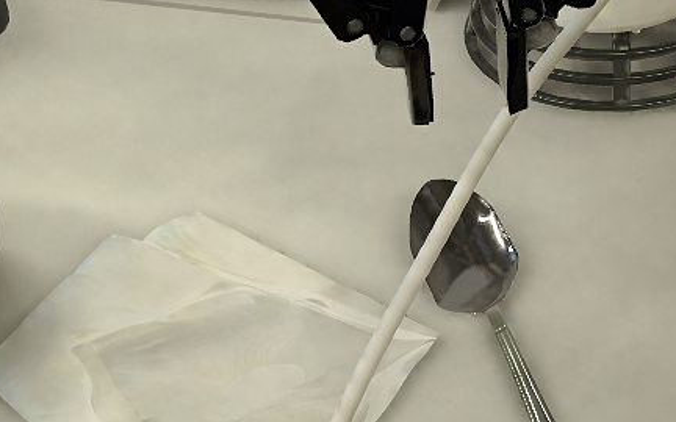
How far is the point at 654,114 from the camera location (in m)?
0.88

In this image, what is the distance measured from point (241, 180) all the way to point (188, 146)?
46mm

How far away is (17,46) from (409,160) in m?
0.27

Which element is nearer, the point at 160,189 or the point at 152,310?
the point at 152,310

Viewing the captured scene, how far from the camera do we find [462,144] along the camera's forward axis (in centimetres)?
87.1

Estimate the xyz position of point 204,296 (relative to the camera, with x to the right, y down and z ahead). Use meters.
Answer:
(-0.065, 0.041, 0.790)

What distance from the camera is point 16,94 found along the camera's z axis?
948 mm

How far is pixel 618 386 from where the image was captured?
0.72 meters

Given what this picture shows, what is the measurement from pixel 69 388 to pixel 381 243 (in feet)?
0.57

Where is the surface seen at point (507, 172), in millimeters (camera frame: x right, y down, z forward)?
(88, -20, 849)

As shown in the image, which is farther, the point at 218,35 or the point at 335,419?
the point at 218,35

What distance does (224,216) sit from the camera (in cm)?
84.3

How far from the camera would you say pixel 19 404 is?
744mm

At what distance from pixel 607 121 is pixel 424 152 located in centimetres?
10.0

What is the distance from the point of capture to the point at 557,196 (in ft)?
2.73

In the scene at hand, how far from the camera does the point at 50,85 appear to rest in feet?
3.12

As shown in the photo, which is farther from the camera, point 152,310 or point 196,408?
point 152,310
